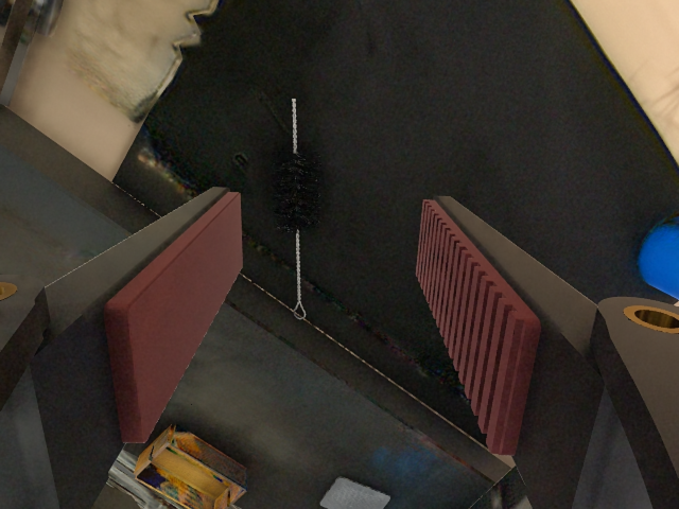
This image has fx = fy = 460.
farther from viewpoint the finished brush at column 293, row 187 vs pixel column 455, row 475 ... pixel column 455, row 475
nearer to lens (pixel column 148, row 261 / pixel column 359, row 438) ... pixel column 148, row 261
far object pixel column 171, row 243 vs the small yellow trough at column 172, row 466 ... small yellow trough at column 172, row 466
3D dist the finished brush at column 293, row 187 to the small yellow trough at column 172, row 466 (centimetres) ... 16
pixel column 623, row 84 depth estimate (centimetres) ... 26
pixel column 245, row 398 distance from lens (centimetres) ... 24
